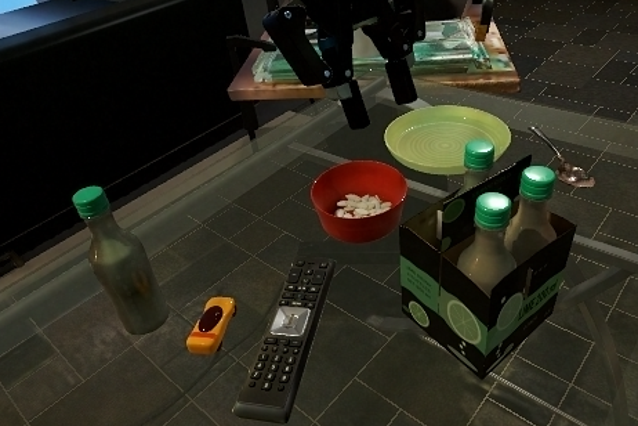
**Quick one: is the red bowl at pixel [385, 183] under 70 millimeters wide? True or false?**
False.

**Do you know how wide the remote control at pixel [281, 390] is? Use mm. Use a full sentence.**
In reality, the remote control at pixel [281, 390] is 48 millimeters wide.

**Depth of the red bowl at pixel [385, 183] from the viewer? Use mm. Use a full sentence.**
The camera sees the red bowl at pixel [385, 183] at a depth of 652 millimeters.

